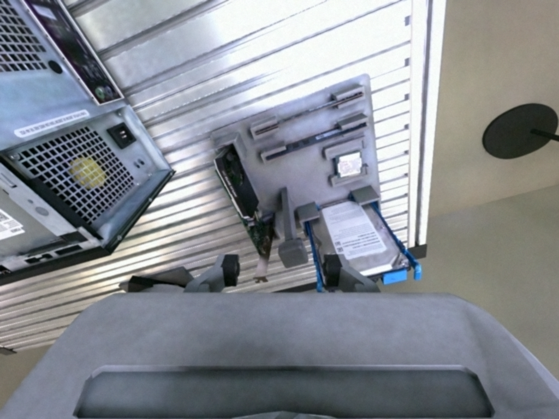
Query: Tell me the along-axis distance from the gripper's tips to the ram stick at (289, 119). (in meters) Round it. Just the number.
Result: 0.16
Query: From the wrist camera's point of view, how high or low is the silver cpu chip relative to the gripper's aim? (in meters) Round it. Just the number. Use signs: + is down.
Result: -0.03
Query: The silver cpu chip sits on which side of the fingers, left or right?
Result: right
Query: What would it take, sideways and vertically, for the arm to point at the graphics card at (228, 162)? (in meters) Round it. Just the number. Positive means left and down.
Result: [0.06, -0.05]
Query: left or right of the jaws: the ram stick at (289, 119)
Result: right
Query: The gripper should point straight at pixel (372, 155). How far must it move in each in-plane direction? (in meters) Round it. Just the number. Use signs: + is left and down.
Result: [-0.14, -0.04]
